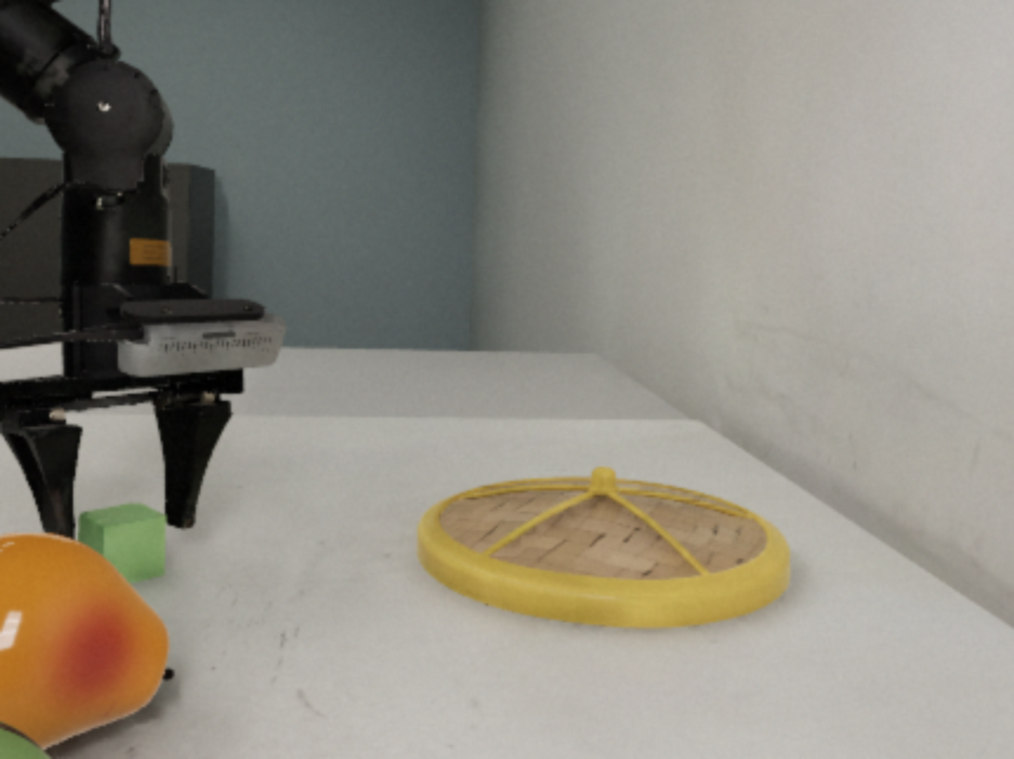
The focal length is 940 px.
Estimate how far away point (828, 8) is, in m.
0.744
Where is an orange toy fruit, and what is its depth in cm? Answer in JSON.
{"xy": [8, 604], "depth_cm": 31.9}
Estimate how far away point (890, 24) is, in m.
0.648
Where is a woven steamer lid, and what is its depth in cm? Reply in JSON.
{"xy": [652, 548], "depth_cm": 51.7}
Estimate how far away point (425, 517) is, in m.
0.581
